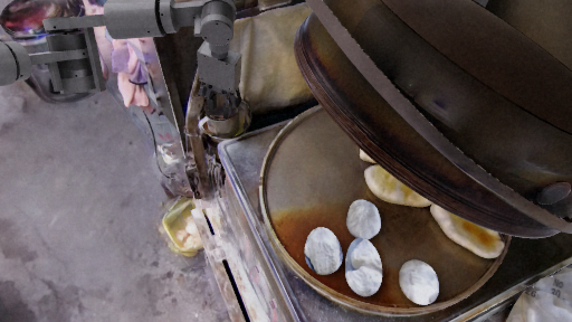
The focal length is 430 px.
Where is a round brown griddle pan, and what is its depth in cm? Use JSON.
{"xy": [311, 192], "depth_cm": 100.2}
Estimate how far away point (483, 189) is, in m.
0.576
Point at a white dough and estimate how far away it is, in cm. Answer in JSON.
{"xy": [358, 226], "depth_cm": 93.5}
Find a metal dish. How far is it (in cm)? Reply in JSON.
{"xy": [247, 120], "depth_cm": 121.3}
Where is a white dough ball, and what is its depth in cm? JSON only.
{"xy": [410, 277], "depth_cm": 86.4}
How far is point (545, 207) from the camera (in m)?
0.601
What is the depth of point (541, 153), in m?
0.532
